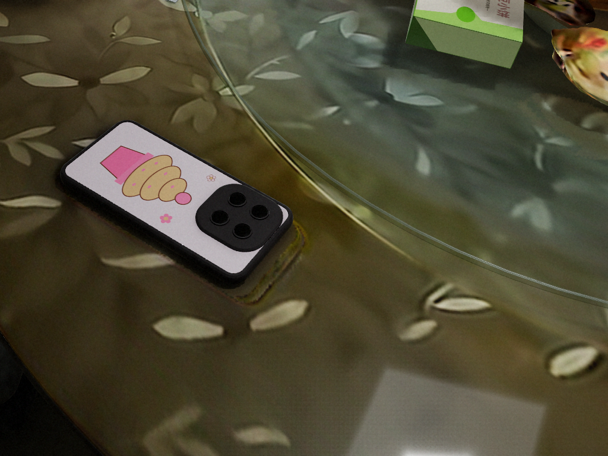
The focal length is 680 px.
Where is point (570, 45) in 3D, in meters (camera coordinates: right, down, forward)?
(0.247, -0.169, 0.626)

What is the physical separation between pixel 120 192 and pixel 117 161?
3.2 centimetres

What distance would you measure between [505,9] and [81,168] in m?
0.41

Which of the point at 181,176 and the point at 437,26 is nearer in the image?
the point at 181,176

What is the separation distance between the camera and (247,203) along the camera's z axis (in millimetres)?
504

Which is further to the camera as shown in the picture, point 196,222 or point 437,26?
point 437,26

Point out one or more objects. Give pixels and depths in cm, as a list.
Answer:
- phone (244, 217): 49.6 cm

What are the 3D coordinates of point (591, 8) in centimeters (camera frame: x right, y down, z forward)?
(28.1, -21.4, 66.0)

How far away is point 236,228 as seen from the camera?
19.19 inches

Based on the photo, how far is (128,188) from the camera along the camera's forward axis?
1.648 ft

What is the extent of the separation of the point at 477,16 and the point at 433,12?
0.136 ft

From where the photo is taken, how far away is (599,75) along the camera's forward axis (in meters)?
0.61

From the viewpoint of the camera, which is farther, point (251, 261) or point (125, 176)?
point (125, 176)

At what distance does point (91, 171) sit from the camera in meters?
0.51

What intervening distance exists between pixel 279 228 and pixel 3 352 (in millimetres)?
733

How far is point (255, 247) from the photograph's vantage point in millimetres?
480

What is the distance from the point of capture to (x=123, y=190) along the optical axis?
1.641 ft

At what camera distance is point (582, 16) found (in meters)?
0.66
